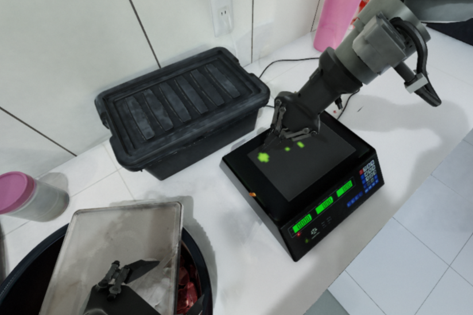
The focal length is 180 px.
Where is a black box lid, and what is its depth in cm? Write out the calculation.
Pixel: (182, 93)
Opposite edges: (111, 133), (254, 74)
Apparent span = √((254 - 111)² + (133 - 74)²) = 155 px
True span ≈ 40.0 cm
Distance = focal length · true span / apparent span = 180 · 40.0 / 155 = 46.5 cm
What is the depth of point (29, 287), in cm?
34.7
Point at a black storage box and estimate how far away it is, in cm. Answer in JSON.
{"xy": [224, 133], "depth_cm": 51.3}
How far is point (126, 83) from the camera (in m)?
0.492
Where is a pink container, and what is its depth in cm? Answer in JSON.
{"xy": [337, 4], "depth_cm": 62.7}
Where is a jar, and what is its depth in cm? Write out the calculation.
Pixel: (49, 198)
Opposite edges: (31, 220), (46, 183)
Apparent span = √((46 - 31)² + (220 - 183)²) = 40 px
True span ≈ 9.7 cm
Distance = focal length · true span / apparent span = 180 · 9.7 / 40 = 43.6 cm
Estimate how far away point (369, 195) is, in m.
0.471
